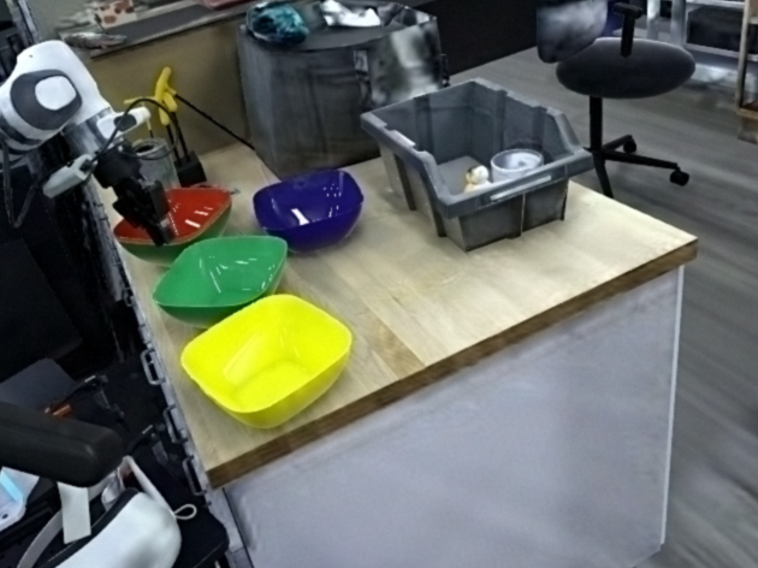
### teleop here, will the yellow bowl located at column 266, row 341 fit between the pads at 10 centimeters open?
no

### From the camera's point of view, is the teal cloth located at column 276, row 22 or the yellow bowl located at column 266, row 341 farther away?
the teal cloth

